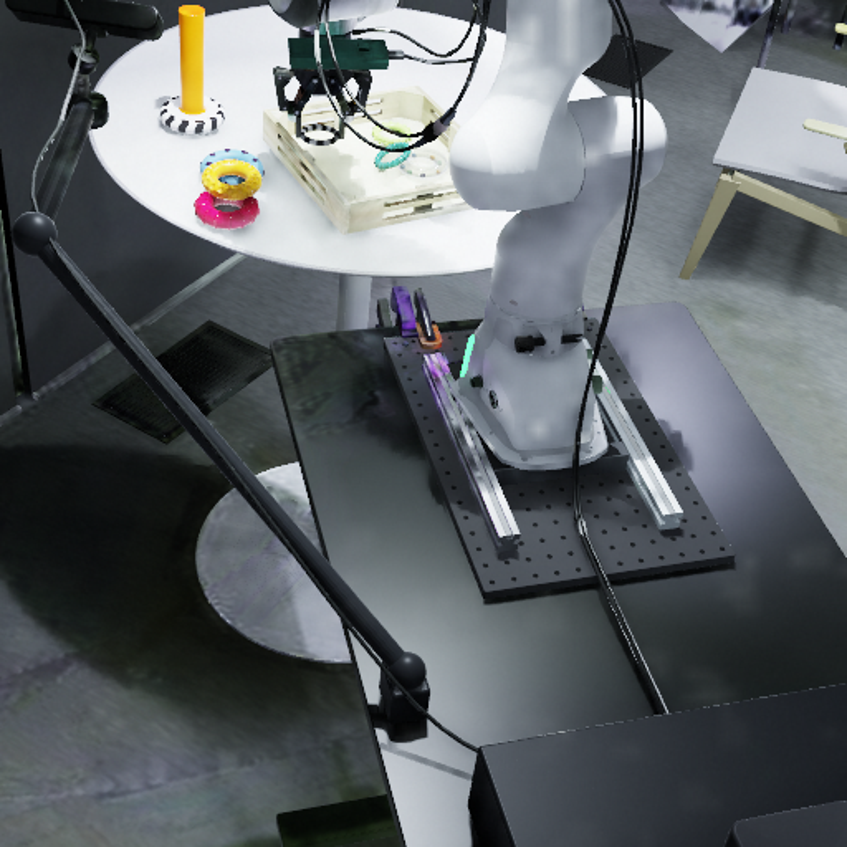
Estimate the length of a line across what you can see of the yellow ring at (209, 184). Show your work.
Real span ~ 9.0 cm
Edge pixels: (201, 179), (263, 179)
Span in the image = 263 - 201 = 62 px
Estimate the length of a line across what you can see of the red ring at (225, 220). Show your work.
Real span ~ 9.2 cm
Edge pixels: (195, 209), (259, 214)
Span in the image = sqrt((259 - 195)**2 + (214 - 209)**2) = 64 px
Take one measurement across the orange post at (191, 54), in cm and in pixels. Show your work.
Real span ~ 19.7 cm
Edge pixels: (191, 5), (191, 133)
Span in the image = 133 - 5 = 128 px
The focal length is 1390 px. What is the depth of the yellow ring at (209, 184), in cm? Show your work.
Distance from the camera = focal length * real span / span in the image = 1390 * 9.0 / 62 = 201.8 cm
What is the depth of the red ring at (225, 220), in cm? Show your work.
Distance from the camera = focal length * real span / span in the image = 1390 * 9.2 / 64 = 199.8 cm
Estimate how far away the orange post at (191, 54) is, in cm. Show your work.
Distance from the camera = focal length * real span / span in the image = 1390 * 19.7 / 128 = 213.9 cm
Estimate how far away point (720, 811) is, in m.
1.236
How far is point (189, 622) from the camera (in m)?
2.842
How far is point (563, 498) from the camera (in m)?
1.640
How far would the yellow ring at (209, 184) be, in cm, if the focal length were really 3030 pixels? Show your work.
Distance from the camera = focal length * real span / span in the image = 3030 * 9.0 / 62 = 439.8 cm
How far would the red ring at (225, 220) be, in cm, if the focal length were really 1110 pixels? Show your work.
Distance from the camera = focal length * real span / span in the image = 1110 * 9.2 / 64 = 159.6 cm
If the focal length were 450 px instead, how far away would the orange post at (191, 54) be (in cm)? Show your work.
Distance from the camera = focal length * real span / span in the image = 450 * 19.7 / 128 = 69.3 cm
